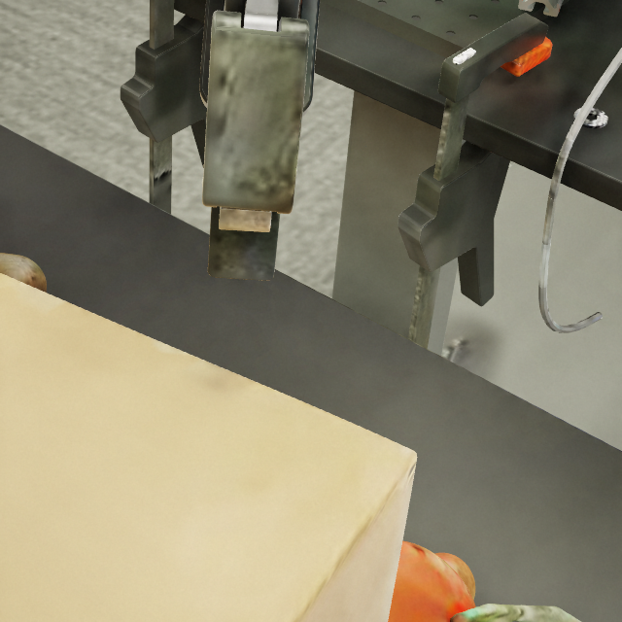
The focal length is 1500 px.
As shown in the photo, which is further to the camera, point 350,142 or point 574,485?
point 350,142

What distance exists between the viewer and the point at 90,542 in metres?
0.489

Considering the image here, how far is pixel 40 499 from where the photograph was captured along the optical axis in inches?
19.75

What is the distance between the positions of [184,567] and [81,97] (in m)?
1.984

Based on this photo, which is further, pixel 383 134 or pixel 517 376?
pixel 517 376

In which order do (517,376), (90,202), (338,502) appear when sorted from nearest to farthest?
(338,502)
(90,202)
(517,376)

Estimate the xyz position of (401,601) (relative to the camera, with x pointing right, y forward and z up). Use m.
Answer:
(0.044, 0.727, -0.140)

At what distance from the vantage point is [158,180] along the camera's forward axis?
41.83 inches

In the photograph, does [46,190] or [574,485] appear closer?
[574,485]

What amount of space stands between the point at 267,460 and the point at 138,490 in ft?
0.152

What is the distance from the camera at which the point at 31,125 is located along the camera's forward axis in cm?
233.0

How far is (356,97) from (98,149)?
1.261 metres

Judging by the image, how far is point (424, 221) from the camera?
2.989ft

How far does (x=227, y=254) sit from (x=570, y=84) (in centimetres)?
48.9

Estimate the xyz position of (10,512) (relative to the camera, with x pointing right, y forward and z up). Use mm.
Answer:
(-99, 497, -67)

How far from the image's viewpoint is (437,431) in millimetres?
903

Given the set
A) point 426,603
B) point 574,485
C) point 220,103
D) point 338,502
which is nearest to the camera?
point 220,103

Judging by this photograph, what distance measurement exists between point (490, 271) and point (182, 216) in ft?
4.024

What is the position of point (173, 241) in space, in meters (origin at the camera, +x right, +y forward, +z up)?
(-0.093, 1.017, 0.047)

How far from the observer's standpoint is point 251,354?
94.1cm

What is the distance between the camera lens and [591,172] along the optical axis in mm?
857

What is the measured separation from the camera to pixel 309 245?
2.162 metres

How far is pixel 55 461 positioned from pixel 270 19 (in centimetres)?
18.2
